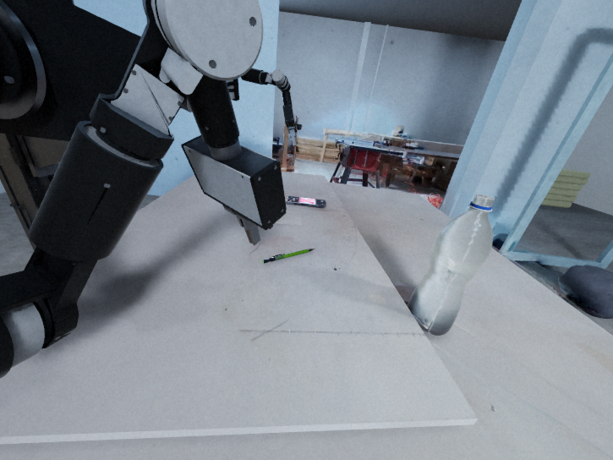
How far away from the viewer does the black phone at (309, 200) sit? In m, please. Answer: ~0.996 m
Between the spot at pixel (484, 267) and the spot at pixel (482, 351), what's closest to the camera? Answer: the spot at pixel (482, 351)
Let me know whether the spot at pixel (362, 249) is farther from the camera than 1 m. Answer: no
From this vantage point, how far off is the spot at pixel (114, 147)? In m, please. Answer: ~0.181 m
Next, the distance between the spot at pixel (53, 403) and the black phone at (309, 200). In m, please. Answer: ~0.861 m
